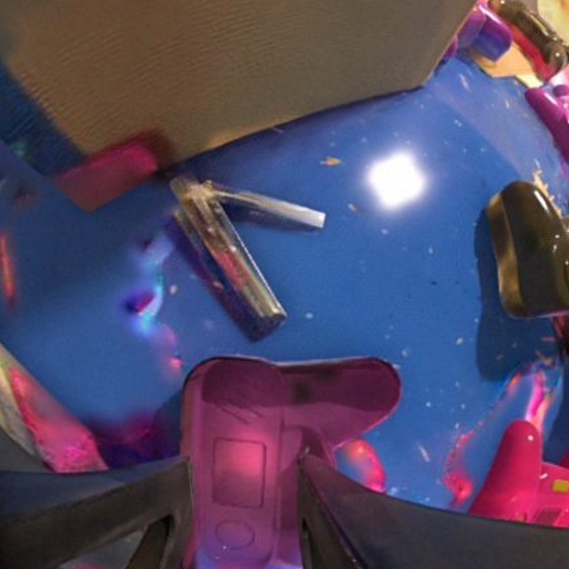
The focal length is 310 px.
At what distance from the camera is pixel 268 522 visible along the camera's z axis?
0.111 metres

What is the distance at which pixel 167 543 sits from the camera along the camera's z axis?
4.6 centimetres

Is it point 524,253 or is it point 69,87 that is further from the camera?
point 524,253

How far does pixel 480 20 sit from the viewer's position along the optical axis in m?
0.144

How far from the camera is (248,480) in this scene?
0.115m

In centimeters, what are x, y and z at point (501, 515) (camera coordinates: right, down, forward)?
(11.3, 12.5, 10.1)

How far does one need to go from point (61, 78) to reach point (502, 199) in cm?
20.3

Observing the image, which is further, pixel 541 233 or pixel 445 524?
pixel 541 233

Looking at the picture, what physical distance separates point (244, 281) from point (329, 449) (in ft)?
0.244

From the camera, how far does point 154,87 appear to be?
0.085m

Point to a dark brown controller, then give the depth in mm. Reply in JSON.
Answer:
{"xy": [568, 277], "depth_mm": 103}

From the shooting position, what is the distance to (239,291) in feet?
0.414

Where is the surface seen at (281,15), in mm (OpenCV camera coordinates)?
(-1, -93, 77)

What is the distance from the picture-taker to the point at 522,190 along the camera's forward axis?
0.402 ft

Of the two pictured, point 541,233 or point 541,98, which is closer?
point 541,233

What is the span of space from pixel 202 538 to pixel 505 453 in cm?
16.4

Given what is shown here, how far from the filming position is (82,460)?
0.090 m

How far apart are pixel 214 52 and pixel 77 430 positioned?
163 millimetres
